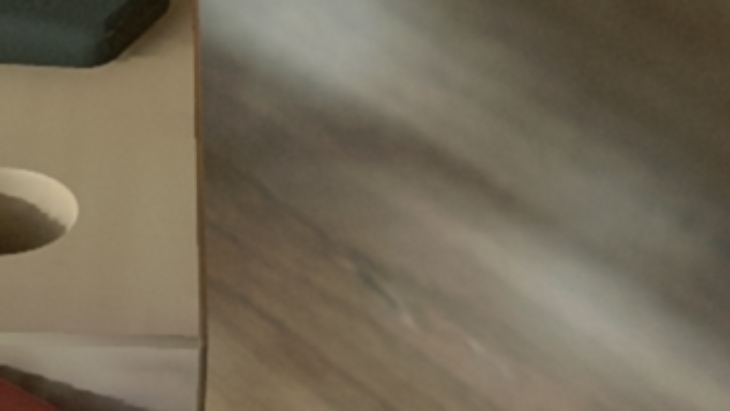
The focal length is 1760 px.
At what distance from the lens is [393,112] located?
0.251m

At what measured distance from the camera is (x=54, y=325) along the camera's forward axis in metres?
0.115

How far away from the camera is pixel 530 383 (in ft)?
0.803

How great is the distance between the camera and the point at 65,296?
4.63 inches

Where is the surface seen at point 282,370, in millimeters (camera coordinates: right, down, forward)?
(-12, 24, 259)

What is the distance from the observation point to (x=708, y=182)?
23.4 centimetres

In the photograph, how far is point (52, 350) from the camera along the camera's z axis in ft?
0.374

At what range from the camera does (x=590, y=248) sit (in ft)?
0.790

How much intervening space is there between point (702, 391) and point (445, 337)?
1.42 inches

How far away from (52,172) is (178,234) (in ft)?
0.041

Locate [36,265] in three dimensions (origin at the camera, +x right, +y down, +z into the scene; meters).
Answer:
(-0.023, 0.004, 0.120)

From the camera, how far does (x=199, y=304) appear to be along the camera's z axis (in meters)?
0.118

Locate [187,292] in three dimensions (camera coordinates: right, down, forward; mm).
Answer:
(-12, 6, 119)

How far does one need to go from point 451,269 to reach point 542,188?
0.057 feet

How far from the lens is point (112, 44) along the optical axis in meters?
0.145
